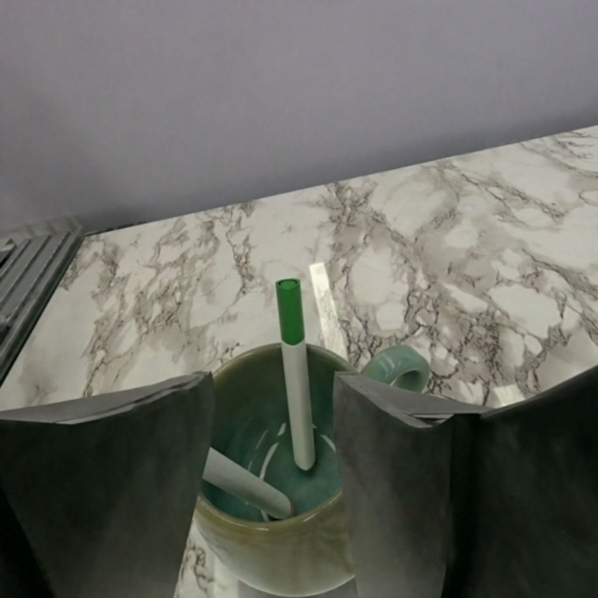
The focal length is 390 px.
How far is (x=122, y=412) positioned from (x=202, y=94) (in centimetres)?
50.1

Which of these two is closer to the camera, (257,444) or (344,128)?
(257,444)

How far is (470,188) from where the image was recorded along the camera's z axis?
1.427 feet

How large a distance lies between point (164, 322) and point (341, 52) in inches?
14.32

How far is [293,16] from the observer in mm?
422

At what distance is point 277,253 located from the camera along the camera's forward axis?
415 mm

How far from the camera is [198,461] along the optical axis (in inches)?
3.56

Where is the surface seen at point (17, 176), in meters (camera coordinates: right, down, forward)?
(-0.372, -0.163, 0.510)

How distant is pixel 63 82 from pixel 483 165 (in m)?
0.505

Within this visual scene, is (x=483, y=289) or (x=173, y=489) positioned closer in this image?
(x=173, y=489)

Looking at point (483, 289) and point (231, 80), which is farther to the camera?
point (231, 80)

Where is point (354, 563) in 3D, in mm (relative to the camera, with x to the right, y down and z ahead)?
(11, 53, 78)

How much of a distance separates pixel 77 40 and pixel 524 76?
1.708ft

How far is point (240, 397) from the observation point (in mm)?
235

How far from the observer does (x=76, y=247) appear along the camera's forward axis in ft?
1.754

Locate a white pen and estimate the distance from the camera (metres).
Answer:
[247, 483], 0.182 metres

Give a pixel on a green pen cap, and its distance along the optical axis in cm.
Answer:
[288,325], 18.3 cm

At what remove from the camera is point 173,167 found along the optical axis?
51.9 cm

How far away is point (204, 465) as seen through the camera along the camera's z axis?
96 millimetres
